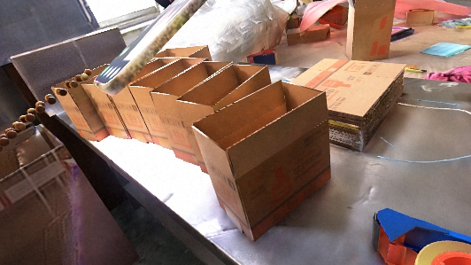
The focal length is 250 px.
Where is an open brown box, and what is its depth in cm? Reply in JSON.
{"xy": [262, 159], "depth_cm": 38.8}
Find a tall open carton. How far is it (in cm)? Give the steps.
Pixel: (369, 35)
Opposite edges: (348, 22), (393, 20)
Size in pixels = sqrt((393 - 348)^2 + (22 - 20)^2) = 45 px
True size ≈ 17.9 cm
Distance = focal length * true size / size in pixels = 250 * 17.9 / 45 = 99.4 cm
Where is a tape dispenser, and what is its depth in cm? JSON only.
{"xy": [451, 253], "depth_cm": 31.4}
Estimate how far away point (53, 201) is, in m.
0.978
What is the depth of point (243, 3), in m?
1.086
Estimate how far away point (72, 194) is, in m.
1.033
